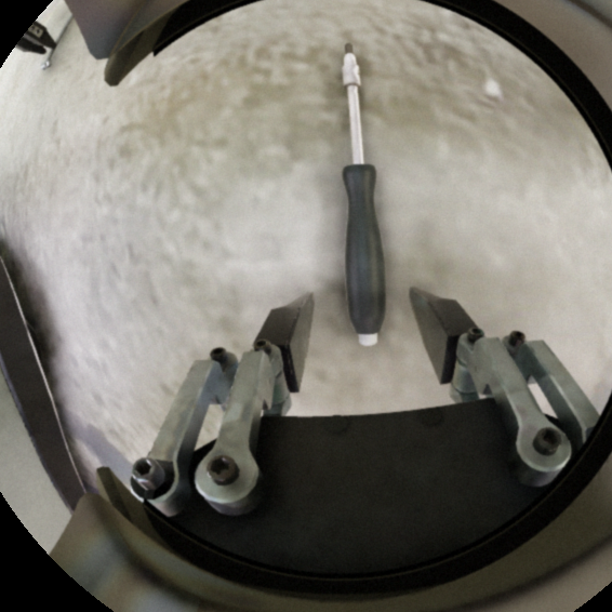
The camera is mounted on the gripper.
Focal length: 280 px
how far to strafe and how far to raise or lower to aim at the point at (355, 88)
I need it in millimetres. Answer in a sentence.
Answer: To face the point at (355, 88) head-on, the hand should translate 3mm to the left and 110mm up.
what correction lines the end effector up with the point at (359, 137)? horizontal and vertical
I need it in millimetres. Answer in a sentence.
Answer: Getting the TCP in line with the point at (359, 137) takes 1mm to the left and 80mm up.
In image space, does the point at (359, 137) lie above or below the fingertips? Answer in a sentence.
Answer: In the picture, the point at (359, 137) is above the fingertips.
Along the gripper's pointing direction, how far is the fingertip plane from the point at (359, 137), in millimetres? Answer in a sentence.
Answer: The approach depth from the fingertips to the point at (359, 137) is about 19mm.
